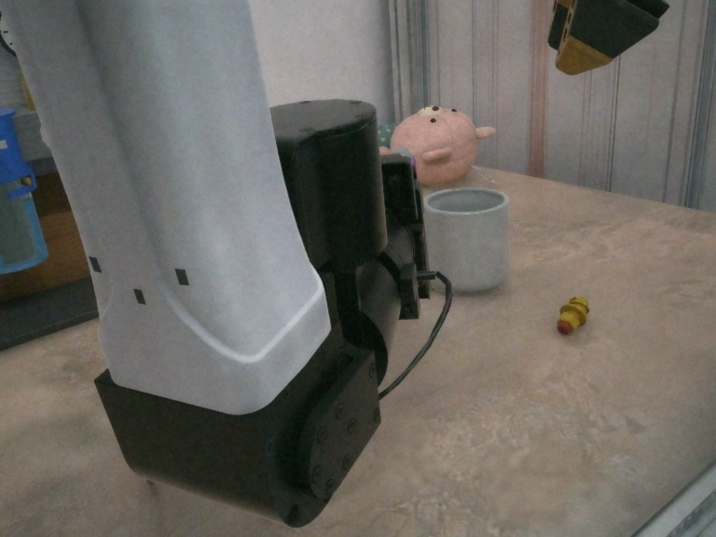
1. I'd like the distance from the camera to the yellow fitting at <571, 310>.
49.1cm.
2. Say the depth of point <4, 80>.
55.8cm.
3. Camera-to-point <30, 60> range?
16.9cm.
